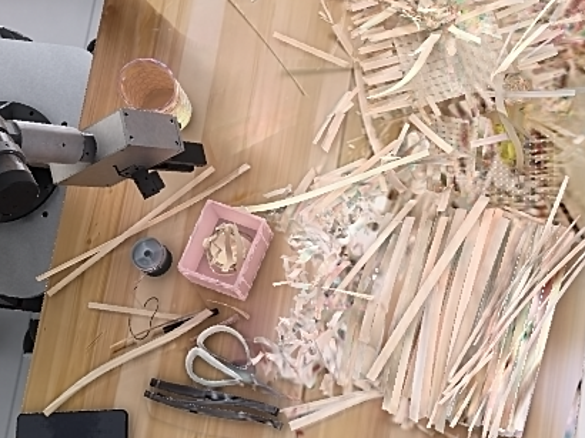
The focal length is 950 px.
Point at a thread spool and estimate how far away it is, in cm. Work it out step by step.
Pixel: (153, 264)
Opposite edges: (142, 238), (160, 275)
Apparent size = sqrt((160 - 142)^2 + (275 - 238)^2) = 41 px
True size ≈ 5.8 cm
Depth = focal length * true size / apparent size = 950 * 5.8 / 41 = 134.4 cm
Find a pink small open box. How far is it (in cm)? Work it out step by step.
Pixel: (197, 260)
Opposite edges: (192, 233), (260, 262)
Apparent size = sqrt((260 - 192)^2 + (262 - 233)^2) = 74 px
True size ≈ 10.6 cm
Depth = focal length * true size / apparent size = 950 * 10.6 / 74 = 136.1 cm
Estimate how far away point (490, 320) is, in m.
1.30
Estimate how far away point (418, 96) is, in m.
1.39
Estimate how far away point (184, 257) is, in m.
1.31
